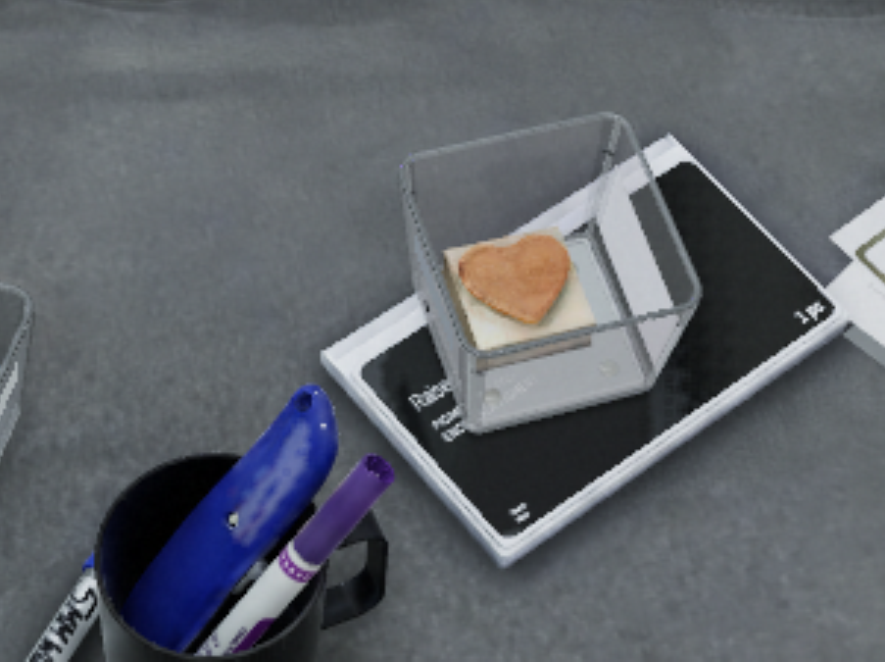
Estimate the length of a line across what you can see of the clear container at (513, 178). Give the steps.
Physical span ≈ 11.7 cm
Opposite edges: (518, 129), (587, 405)
Apparent span = √((587 − 518)² + (405 − 129)²) = 284 px
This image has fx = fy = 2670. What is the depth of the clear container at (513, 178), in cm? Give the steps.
Depth = focal length × physical span / apparent span = 2670 × 11.7 / 284 = 110.0 cm
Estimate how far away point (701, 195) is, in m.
1.181
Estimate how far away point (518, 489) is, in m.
1.084
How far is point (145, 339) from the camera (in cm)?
112.5
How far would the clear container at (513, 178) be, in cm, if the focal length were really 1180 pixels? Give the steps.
Depth = focal length × physical span / apparent span = 1180 × 11.7 / 284 = 48.6 cm
